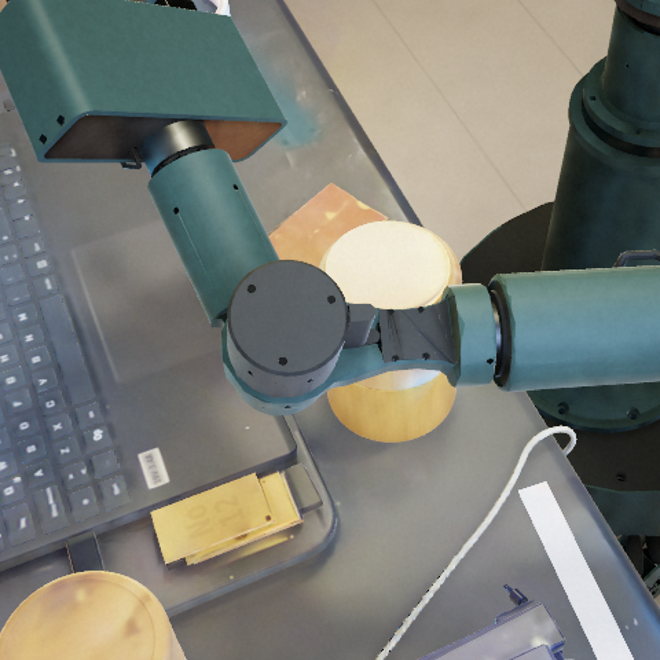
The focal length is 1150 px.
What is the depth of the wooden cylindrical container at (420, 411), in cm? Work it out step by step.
Physical span ≈ 7.6 cm
Opposite edges: (337, 417), (453, 403)
Apparent span = √((453 − 337)² + (417 − 403)²) = 117 px
Depth = focal length × physical span / apparent span = 1150 × 7.6 / 117 = 74.7 cm
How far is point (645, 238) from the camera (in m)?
1.19
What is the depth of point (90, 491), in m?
0.69
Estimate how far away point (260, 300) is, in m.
0.51
